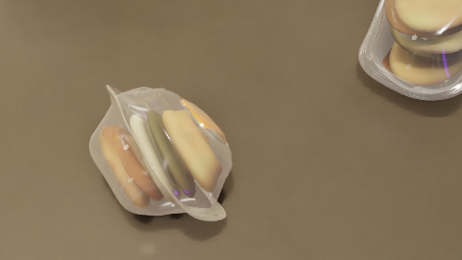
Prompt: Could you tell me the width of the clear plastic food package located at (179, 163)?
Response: 0.038 m

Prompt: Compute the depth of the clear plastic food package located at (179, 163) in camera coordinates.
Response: 0.179 m

